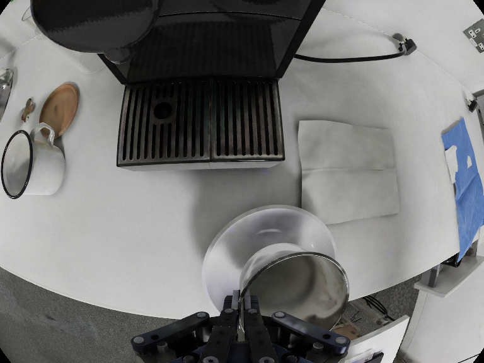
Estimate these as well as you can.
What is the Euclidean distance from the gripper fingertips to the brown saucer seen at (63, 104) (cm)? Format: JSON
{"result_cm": 38.6}
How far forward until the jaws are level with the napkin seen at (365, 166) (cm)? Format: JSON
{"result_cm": 10.1}
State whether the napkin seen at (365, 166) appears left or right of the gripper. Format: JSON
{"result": "right"}
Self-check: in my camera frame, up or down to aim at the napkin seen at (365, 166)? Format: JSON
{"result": "up"}
